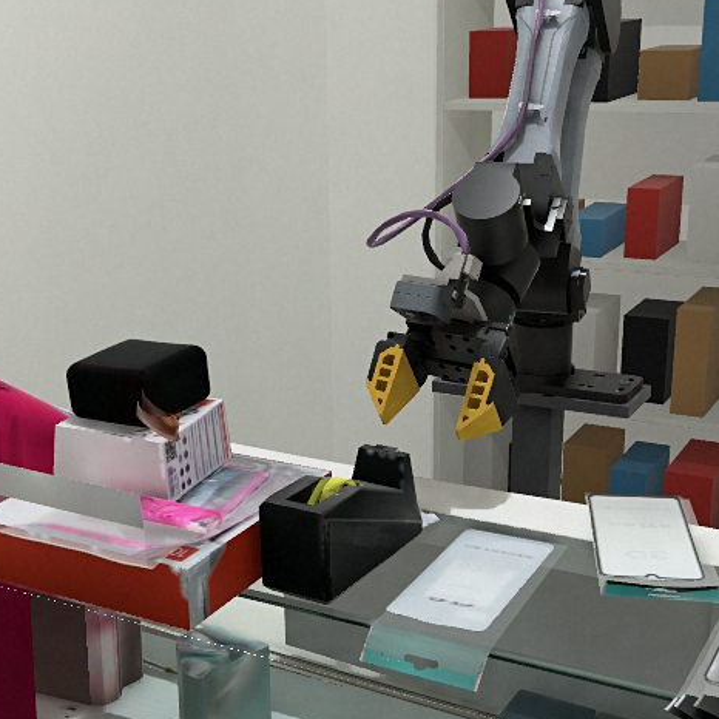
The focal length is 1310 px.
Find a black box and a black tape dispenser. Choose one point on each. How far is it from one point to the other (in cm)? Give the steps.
Black box: pixel (148, 389), depth ~ 97.2 cm
Black tape dispenser: pixel (375, 516), depth ~ 97.9 cm
Gap across the image ~ 19.4 cm
Depth gap = 97.9 - 97.2 = 0.7 cm
Distance = sqrt(gap across the image**2 + depth gap**2) = sqrt(19.4**2 + 0.7**2) = 19.4 cm
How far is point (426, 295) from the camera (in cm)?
105.4
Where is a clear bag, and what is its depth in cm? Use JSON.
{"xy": [124, 525], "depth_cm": 84.3}
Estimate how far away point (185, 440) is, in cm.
98.9
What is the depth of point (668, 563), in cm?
96.0
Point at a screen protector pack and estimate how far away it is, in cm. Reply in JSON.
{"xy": [650, 546], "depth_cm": 98.9}
